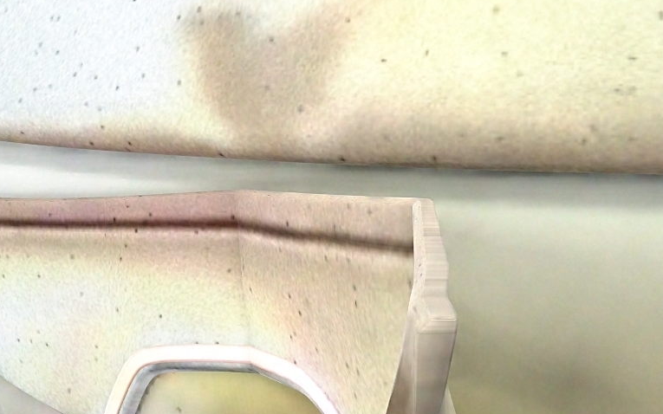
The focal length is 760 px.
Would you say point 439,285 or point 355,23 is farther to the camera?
point 355,23

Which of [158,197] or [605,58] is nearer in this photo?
[605,58]

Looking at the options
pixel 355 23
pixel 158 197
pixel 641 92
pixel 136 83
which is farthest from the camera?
pixel 158 197

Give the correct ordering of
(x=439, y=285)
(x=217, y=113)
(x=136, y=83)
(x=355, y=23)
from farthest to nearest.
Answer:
1. (x=136, y=83)
2. (x=217, y=113)
3. (x=355, y=23)
4. (x=439, y=285)

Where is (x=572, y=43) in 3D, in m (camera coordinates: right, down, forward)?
(0.086, -0.058, 0.273)

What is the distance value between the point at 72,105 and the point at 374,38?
0.561 feet

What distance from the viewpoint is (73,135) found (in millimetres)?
400

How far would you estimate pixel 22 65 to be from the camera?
414 mm

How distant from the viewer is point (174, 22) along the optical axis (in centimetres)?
36.5

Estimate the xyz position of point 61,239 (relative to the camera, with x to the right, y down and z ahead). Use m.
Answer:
(-0.153, 0.019, 0.440)

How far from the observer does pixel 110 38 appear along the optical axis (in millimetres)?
384

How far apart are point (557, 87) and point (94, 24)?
0.235 metres

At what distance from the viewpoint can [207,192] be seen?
0.384 meters

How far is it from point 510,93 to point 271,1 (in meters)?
0.118

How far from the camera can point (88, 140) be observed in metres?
0.397

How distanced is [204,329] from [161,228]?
0.188 feet

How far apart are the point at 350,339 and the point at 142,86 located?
16.8cm

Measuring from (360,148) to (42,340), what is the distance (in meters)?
0.254

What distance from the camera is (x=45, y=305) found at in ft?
1.492

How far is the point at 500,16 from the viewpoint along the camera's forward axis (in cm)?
28.7

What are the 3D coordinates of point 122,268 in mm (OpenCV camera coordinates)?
(-113, 33, 419)

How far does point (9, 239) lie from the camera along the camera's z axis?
46.3 cm

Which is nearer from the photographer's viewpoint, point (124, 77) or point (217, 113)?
point (217, 113)
